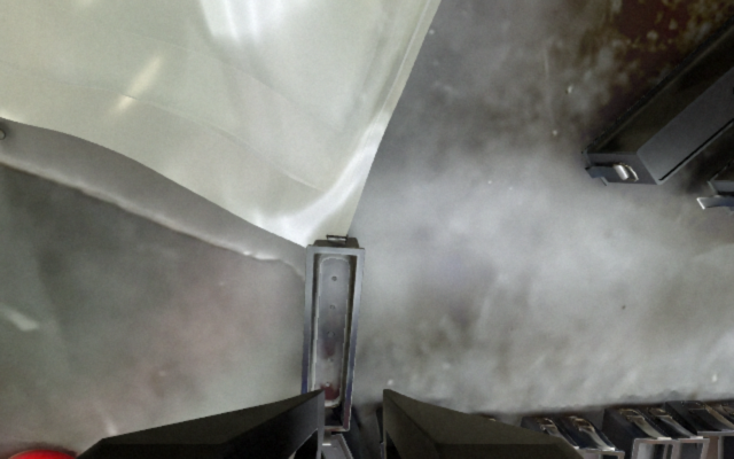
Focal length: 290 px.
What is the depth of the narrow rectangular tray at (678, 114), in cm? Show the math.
Real size ≈ 4.9 cm
Endpoints: (653, 87), (707, 146)
Apparent size = √((707 - 653)² + (146 - 87)²) = 80 px
Depth = focal length · real size / apparent size = 290 · 4.9 / 80 = 17.8 cm
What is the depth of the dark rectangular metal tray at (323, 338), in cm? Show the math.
Real size ≈ 3.2 cm
Endpoints: (302, 337), (356, 340)
Apparent size = √((356 - 302)² + (340 - 337)²) = 54 px
Depth = focal length · real size / apparent size = 290 · 3.2 / 54 = 17.2 cm
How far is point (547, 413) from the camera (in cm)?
25.1
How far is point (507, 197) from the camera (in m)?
0.197
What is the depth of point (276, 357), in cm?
22.2
